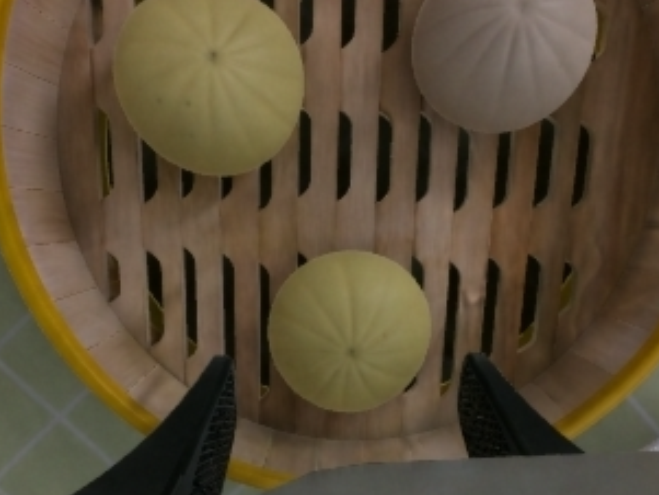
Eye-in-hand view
Query: 8 cm wide hole, the yellow steamed bun at (351, 329) pass or not
(Y/N)
Result: Y
